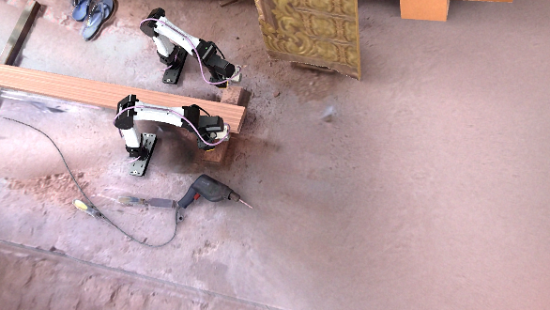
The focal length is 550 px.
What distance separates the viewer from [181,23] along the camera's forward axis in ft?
8.909

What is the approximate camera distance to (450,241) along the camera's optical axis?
1.992 m

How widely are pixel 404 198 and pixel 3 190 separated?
5.984 feet

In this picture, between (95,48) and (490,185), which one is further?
(95,48)

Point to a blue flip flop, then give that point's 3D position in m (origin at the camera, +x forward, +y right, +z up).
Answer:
[97,20], at (2.846, -0.908, 0.688)

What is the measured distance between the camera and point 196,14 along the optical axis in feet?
8.898

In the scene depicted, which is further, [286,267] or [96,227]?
[96,227]

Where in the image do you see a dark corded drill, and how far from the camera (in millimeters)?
(212,189), 2251 millimeters

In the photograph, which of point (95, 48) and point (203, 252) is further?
point (95, 48)

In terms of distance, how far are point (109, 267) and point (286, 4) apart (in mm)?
1286

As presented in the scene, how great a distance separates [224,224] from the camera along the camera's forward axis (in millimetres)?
2244

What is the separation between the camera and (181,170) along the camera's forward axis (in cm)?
239.2

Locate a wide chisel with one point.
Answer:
[160, 203]

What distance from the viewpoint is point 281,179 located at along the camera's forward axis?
2.256 m

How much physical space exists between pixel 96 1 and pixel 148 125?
2.813ft

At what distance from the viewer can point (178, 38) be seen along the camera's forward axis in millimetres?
2162

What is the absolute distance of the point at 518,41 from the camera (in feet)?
7.300

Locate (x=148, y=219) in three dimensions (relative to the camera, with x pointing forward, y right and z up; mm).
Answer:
(2342, -532, -271)

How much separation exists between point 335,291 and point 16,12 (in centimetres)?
230.7

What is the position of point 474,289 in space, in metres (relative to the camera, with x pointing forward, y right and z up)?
(1.909, 0.690, -0.466)
